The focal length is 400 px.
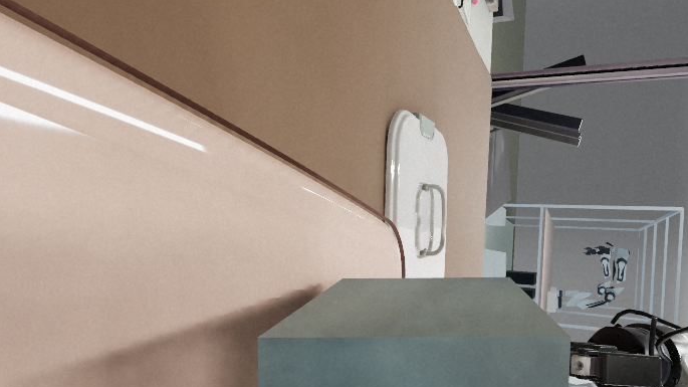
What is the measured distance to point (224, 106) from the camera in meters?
0.336

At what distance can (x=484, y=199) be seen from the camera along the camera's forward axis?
112.4 centimetres

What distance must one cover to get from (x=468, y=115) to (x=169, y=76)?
2.552ft

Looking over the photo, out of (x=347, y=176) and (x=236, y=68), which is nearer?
(x=236, y=68)

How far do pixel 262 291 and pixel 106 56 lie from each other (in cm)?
8.4

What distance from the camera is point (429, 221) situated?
27.15 inches

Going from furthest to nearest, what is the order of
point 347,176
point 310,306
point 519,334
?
point 347,176 → point 310,306 → point 519,334

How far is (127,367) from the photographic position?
11.7cm

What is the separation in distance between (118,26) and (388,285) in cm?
22.0

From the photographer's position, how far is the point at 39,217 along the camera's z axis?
0.104 meters

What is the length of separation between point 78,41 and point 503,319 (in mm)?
124

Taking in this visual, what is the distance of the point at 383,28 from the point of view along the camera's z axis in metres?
0.559

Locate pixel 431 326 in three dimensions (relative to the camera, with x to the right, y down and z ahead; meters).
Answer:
(0.025, 0.036, 0.102)

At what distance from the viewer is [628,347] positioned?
0.352 m

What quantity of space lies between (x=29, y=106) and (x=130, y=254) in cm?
3.9

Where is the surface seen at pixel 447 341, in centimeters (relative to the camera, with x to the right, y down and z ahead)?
(2.7, 3.6, 9.2)

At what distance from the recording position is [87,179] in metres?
0.113

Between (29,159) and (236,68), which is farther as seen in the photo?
(236,68)

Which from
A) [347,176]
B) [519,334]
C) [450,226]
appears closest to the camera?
[519,334]

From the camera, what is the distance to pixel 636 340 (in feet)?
1.142

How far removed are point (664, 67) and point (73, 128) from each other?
125.6 centimetres

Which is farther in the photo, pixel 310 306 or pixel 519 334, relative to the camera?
pixel 310 306

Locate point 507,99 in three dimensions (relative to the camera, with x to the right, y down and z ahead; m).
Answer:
(0.587, -0.322, 1.329)
